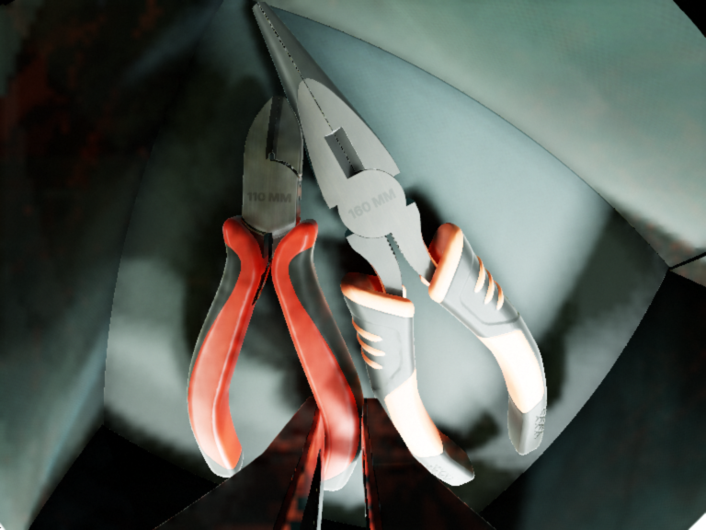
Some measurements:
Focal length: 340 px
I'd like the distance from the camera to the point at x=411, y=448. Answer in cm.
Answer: 9.5
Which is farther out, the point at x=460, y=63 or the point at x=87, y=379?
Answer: point at x=87, y=379
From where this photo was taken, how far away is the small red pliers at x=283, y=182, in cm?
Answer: 6.9
